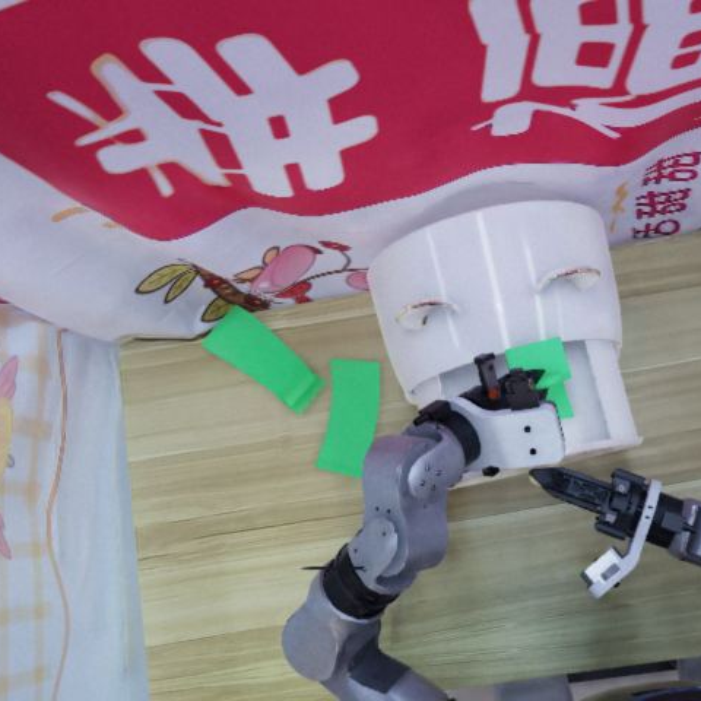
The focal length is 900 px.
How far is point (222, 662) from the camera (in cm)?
106.2
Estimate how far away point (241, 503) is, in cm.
109.6
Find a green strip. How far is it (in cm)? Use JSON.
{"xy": [351, 396], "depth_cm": 110.6}
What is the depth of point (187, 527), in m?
1.10
